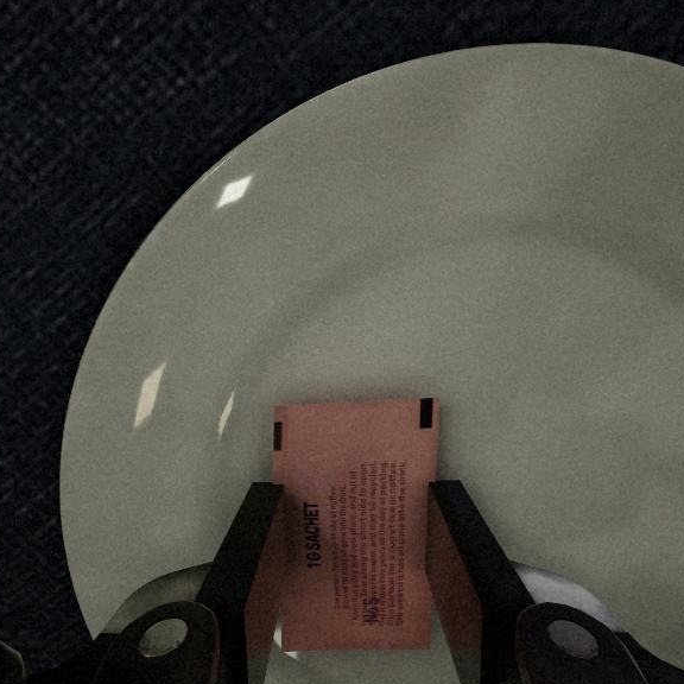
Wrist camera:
Question: Work out how far the pink packet @ (350, 500) is from the camera's viewpoint.
Answer: approximately 8.4 cm

Question: Tell me the distance between the spot at (597, 355) and the pink packet @ (350, 500).
Answer: approximately 6.5 cm

Question: Estimate how far from the lens the spot at (50, 514) is.
Answer: approximately 9.5 cm

Question: What's the camera's distance to the spot at (472, 508)?
Answer: approximately 7.3 cm

Question: How far does the camera sit from the spot at (366, 203)?
Answer: approximately 7.7 cm

Question: how far apart the spot at (472, 508) and the spot at (366, 203)
Answer: approximately 6.4 cm

Question: The spot at (432, 43) — depth?
Answer: approximately 8.2 cm

Question: From the spot at (50, 514), how far is the spot at (206, 530)?
Answer: approximately 4.2 cm

